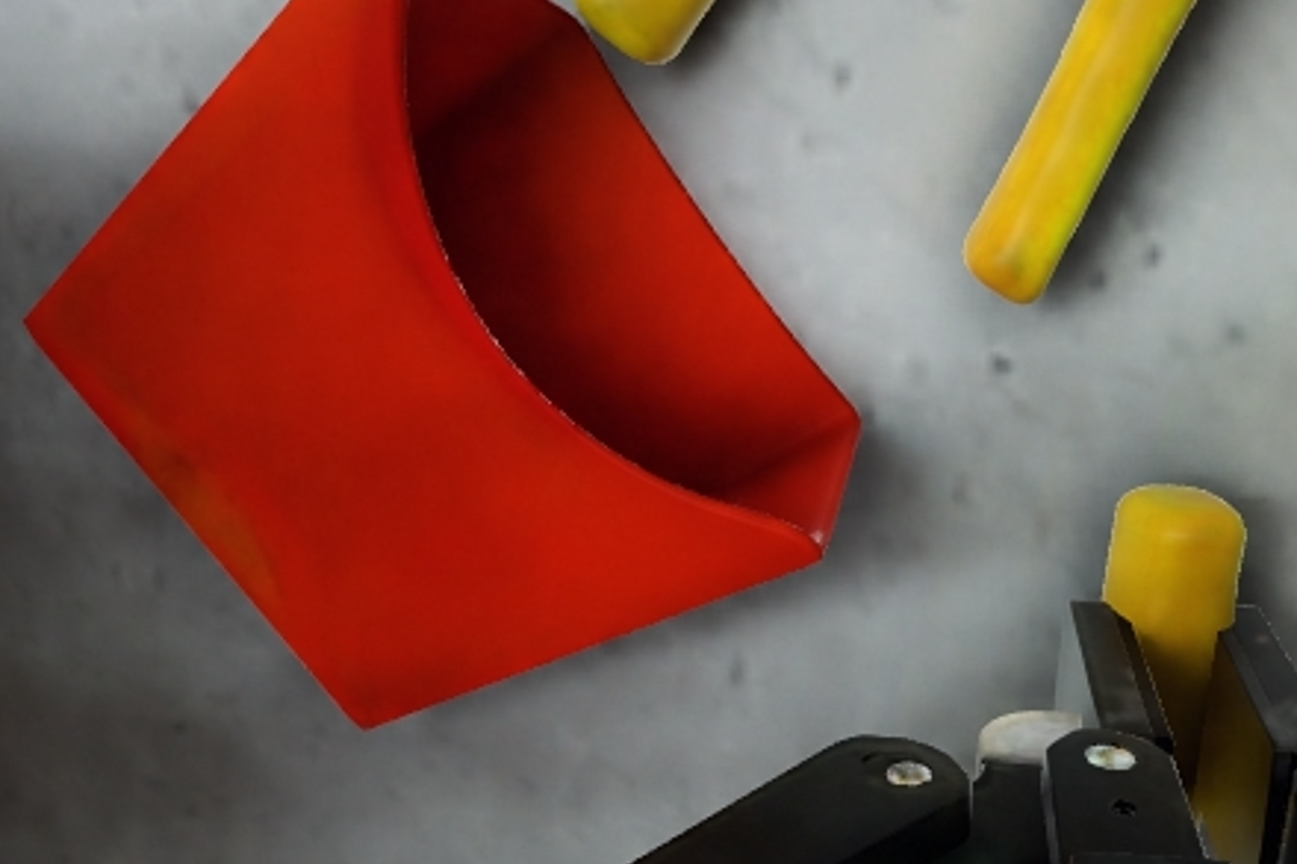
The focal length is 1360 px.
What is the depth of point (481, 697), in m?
0.182
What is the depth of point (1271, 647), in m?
0.151
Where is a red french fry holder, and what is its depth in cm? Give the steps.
Position in the image: (502, 405)
Opposite edges: (221, 80), (668, 615)
Size in the image = sqrt((668 - 221)^2 + (615 - 80)^2) = 697 px
True size: about 6.6 cm
Depth = focal length * true size / size in the image = 1360 * 6.6 / 697 = 12.9 cm
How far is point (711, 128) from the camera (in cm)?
15.6
